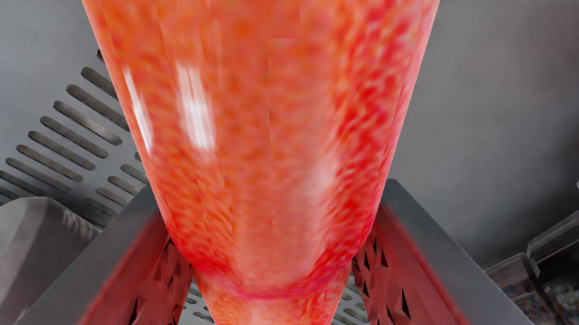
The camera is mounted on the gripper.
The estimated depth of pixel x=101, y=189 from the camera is 5.0 inches.
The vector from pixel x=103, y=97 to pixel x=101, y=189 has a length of 1.5 inches.
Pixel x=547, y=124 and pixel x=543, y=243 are 1.6 inches apart.
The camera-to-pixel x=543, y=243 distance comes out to 5.0 inches.
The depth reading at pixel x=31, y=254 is 3.9 inches.
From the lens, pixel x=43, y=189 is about 4.9 inches away.
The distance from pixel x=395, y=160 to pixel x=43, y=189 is 4.3 inches.
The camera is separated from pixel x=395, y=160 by 4.8 inches.
